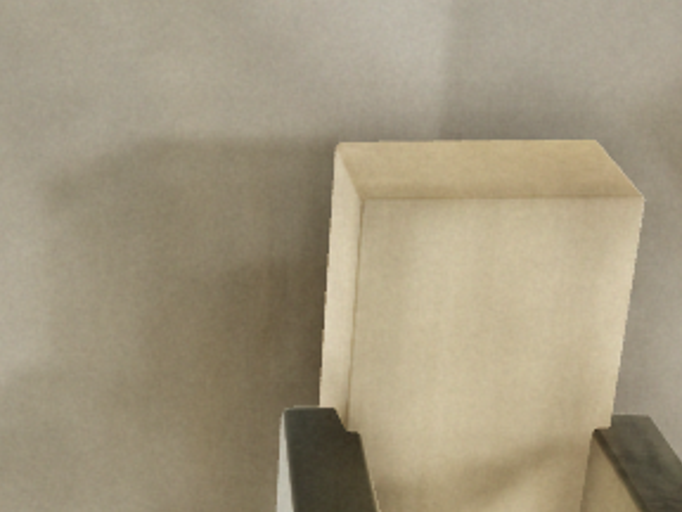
depth reading for the surface at (661, 288): 0.19m
camera-to-surface at (81, 401) distance: 0.19m
range the surface at (661, 288) to the surface at (197, 458): 0.06m
farther from lens, the surface at (166, 482) or the surface at (327, 437): The surface at (166, 482)
the surface at (197, 458) camera depth: 0.20m
the surface at (143, 190) z distance from camera: 0.18m
range to the surface at (387, 446): 0.16m
